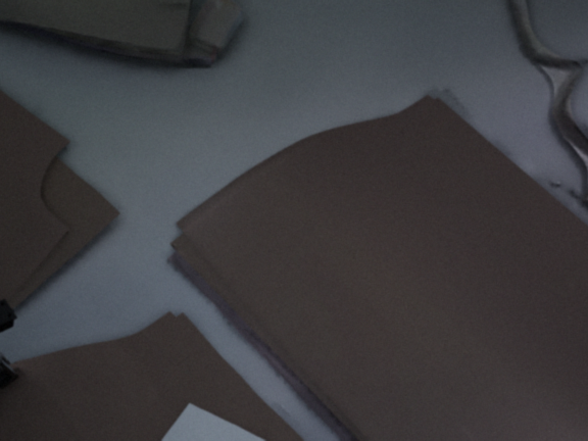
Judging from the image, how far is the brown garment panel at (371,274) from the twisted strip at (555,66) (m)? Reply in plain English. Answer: ~0.36 meters
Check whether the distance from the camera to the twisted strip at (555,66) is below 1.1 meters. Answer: no
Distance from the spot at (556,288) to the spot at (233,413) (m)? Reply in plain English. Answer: I get 0.40 meters.
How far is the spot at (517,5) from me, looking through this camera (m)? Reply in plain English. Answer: 1.80 meters, roughly.
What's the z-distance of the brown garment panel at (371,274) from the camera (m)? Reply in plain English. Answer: That's 1.64 meters.
